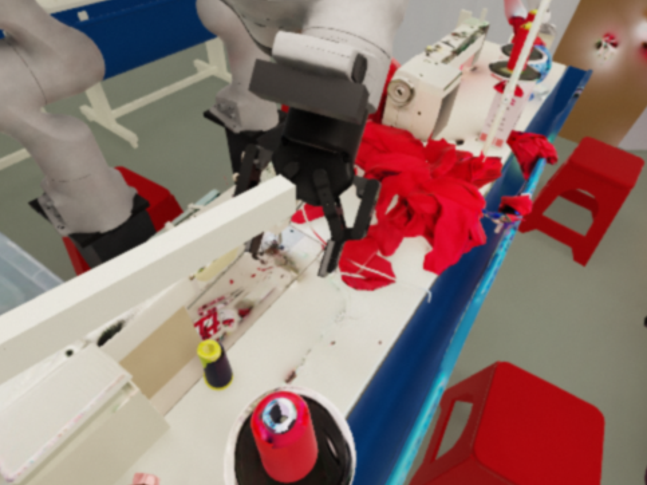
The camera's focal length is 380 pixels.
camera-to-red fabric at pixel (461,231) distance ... 88.0 cm
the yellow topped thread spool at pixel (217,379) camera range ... 64.8 cm
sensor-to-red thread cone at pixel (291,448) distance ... 30.4 cm
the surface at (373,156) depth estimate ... 104.6 cm
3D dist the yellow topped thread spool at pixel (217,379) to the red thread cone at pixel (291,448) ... 37.9 cm
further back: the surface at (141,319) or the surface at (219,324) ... The surface at (219,324)
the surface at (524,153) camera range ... 116.6 cm
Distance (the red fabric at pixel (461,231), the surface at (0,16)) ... 89.4 cm
